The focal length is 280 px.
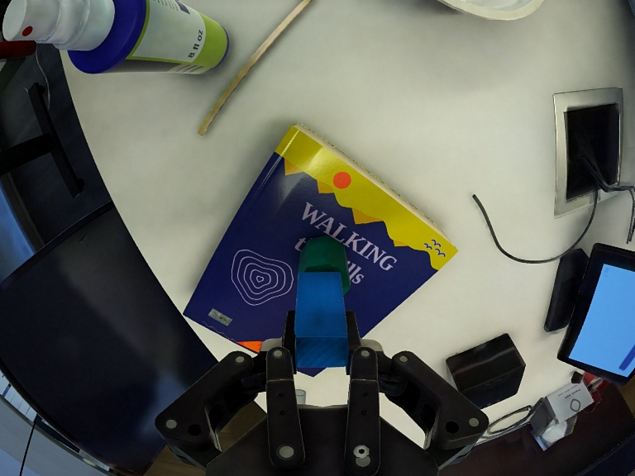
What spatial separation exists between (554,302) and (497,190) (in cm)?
26.1

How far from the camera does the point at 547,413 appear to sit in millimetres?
533

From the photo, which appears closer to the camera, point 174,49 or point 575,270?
point 174,49

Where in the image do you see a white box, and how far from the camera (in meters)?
(565, 408), 0.484 meters

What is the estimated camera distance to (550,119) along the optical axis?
21.3cm

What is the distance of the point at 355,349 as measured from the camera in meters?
0.137

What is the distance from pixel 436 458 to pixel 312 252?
164 mm

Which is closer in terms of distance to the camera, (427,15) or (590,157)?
(427,15)

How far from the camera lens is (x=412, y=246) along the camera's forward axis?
0.239 metres

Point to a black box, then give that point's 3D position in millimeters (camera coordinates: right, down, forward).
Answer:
[491, 376], at (261, 208, 331)

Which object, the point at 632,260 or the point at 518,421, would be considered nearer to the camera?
the point at 632,260

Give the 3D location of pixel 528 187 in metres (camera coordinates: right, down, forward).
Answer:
(0.240, -0.058, 0.254)

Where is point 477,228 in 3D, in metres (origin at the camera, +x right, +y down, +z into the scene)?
(0.179, -0.011, 0.281)

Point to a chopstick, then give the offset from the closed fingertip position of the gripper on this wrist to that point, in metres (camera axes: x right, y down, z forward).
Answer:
(245, 72), offset (-0.063, -0.192, 0.028)

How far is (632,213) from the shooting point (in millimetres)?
256

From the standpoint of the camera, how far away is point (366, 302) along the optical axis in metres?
0.272

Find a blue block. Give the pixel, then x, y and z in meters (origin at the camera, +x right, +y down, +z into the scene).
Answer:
(330, 330), at (0.007, 0.051, 0.149)

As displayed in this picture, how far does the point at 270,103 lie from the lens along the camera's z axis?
22.2 centimetres

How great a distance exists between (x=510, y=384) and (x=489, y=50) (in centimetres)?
46.9

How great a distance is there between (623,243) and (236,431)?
72.79 inches

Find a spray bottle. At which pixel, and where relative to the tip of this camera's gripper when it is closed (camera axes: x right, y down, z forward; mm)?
(191, 47), offset (-80, -171, -40)

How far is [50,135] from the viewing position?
79.3 cm
